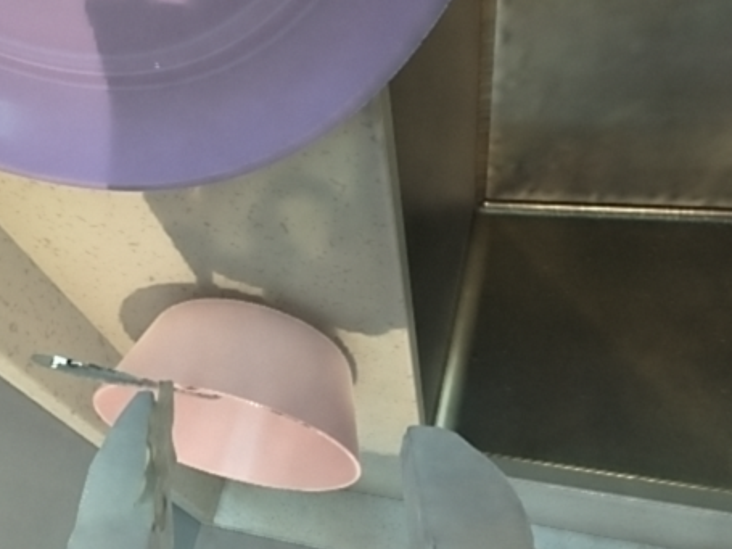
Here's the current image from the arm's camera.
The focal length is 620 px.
Depth-wise, of the spot at x=34, y=504 and the spot at x=702, y=298, the nearer is the spot at x=34, y=504.
Looking through the camera, the spot at x=625, y=229 is about 467 millimetres away.
Between the spot at x=139, y=36 and the spot at x=583, y=482, the one more in the foreground is the spot at x=139, y=36.
Between the spot at x=246, y=437 and the spot at x=699, y=313, the greater distance from the camera belongs to the spot at x=699, y=313.
The actual distance between the spot at x=699, y=313 and the spot at x=625, y=229 is close to 77 millimetres.
The actual distance between the spot at x=246, y=437 and the spot at x=139, y=36 is close to 217 millimetres.
The real-world distance between the spot at x=583, y=482 and the spot at x=702, y=298 is approximately 151 millimetres.
